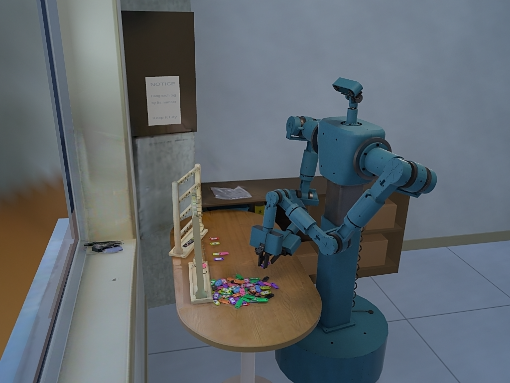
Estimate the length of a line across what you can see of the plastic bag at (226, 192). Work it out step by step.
Actual span: about 21.7 cm
Edges: (213, 193), (249, 192)
Apparent span = sqrt((249 - 213)^2 + (193 - 192)^2) = 36 px
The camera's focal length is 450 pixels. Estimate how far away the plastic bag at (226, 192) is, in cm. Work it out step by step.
Depth = focal length * actual span / apparent span = 450 * 21.7 / 36 = 271.2 cm
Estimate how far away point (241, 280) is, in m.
1.99
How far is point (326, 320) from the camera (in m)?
2.18
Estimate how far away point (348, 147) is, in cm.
179.9
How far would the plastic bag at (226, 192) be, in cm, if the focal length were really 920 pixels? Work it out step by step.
Depth = focal length * actual span / apparent span = 920 * 21.7 / 36 = 554.6 cm
